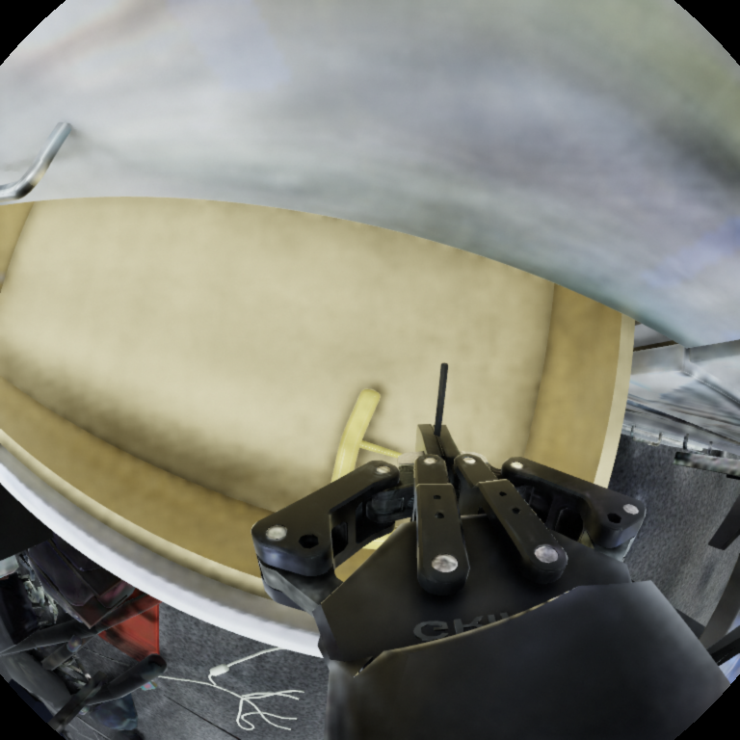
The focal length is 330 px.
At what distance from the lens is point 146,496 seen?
18.2 centimetres

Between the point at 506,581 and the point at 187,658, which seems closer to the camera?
the point at 506,581

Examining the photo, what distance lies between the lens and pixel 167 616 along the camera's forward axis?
0.74 metres

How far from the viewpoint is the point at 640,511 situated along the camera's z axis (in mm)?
75

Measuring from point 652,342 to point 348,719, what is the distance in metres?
0.28

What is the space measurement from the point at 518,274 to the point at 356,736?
11.68 inches

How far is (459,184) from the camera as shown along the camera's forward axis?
0.09m

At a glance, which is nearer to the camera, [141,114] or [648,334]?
[141,114]

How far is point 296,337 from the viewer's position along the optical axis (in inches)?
9.76

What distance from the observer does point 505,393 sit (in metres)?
0.25

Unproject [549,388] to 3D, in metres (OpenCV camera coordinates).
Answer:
(0.141, 0.015, 0.233)

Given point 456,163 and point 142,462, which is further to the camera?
point 142,462

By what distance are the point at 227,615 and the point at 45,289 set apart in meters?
0.40

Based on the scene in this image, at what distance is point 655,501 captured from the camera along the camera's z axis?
796 millimetres

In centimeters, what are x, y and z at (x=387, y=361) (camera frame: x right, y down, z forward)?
(1.3, -0.6, 24.8)

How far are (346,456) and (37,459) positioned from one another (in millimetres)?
238

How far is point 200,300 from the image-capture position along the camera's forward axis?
248 mm
